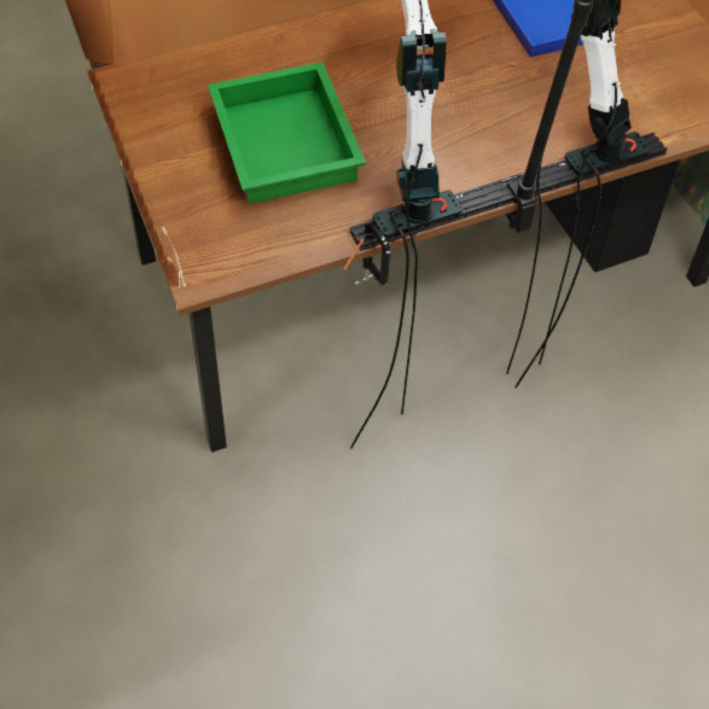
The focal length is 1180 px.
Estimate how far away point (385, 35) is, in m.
3.142
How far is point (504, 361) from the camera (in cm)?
333.6
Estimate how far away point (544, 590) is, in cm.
290.0
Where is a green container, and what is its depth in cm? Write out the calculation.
Location: (269, 123)
Edge pixels: (227, 144), (346, 118)
Size in the image = √((346 - 227)² + (144 - 118)²) = 122 px
Physical size ≈ 29.5 cm
Depth = focal length × physical size / size in the image = 1180 × 29.5 / 122 = 285.3 cm
